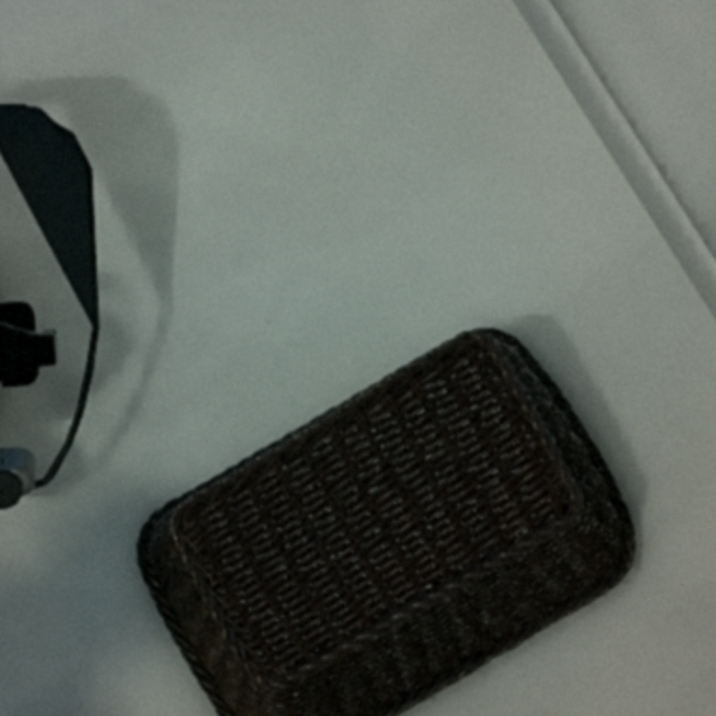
How far is the dark brown woven basket located at (421, 655) to point (410, 138)? 0.37 m
From point (530, 121), how far is point (62, 573)? 0.44 m
Measure point (216, 690) to point (651, 0), straight line. 0.52 m
Depth of point (549, 67) from the viewer? 2.13 m
Looking at this photo, what's the depth of the dark brown woven basket located at (421, 655)? 1.97 m
